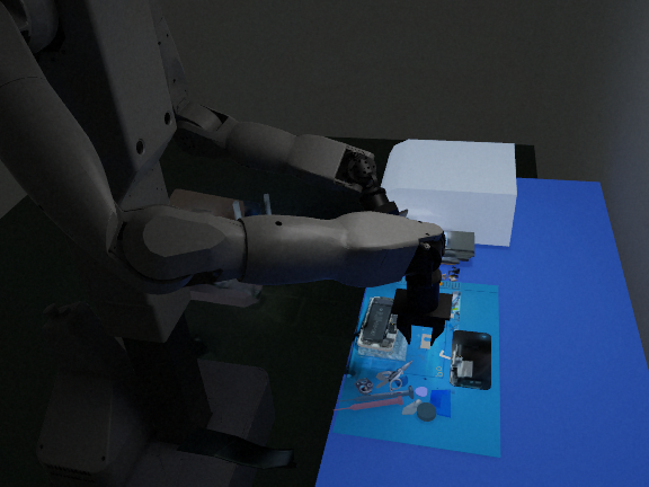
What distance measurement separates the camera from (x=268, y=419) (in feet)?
6.19

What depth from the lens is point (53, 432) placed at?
61.43 inches

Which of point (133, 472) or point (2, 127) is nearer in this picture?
point (2, 127)

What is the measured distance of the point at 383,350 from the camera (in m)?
1.19

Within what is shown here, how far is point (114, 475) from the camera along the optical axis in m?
1.54

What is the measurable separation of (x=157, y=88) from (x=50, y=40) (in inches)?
8.62

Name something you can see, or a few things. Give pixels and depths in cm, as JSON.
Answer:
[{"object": "bubble wrap sheet", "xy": [401, 352], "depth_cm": 119.0}, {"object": "blue repair mat", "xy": [479, 437], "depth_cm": 102.9}, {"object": "black phone screen", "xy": [472, 356], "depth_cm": 116.9}]

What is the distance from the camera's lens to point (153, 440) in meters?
1.70

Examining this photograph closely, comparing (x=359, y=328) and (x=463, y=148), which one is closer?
(x=359, y=328)

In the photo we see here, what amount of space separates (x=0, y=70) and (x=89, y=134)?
277mm

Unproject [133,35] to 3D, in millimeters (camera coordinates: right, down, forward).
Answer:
(-330, -360, 1041)

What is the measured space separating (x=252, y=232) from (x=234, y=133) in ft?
1.90

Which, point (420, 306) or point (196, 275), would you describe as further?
point (420, 306)

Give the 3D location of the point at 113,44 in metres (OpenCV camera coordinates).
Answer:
(-0.346, -0.326, 0.984)

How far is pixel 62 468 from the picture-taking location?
1.53 meters

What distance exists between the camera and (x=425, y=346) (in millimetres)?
1198

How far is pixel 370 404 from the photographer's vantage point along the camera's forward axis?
1085 millimetres

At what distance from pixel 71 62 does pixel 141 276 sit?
423 mm
